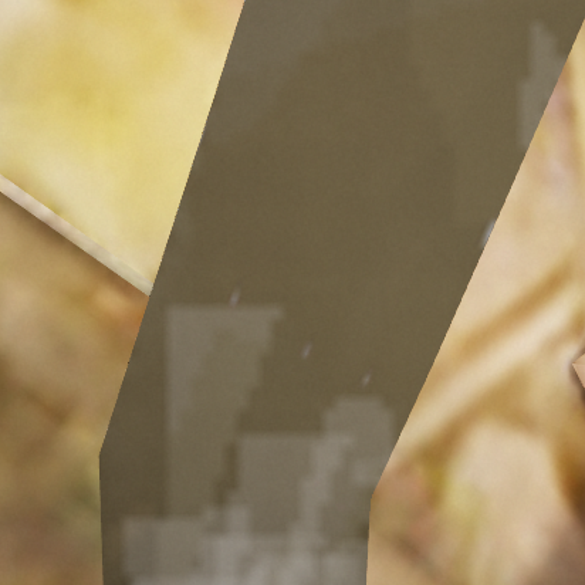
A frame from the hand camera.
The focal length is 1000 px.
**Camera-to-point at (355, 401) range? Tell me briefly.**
Approximately 7.4 centimetres.

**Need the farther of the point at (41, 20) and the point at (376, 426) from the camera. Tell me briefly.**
The point at (41, 20) is further.

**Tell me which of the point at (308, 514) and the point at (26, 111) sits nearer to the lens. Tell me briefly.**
The closer one is the point at (308, 514).

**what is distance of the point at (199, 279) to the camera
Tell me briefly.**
7.0 centimetres, roughly.

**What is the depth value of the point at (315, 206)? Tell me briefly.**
6.8 centimetres, roughly.

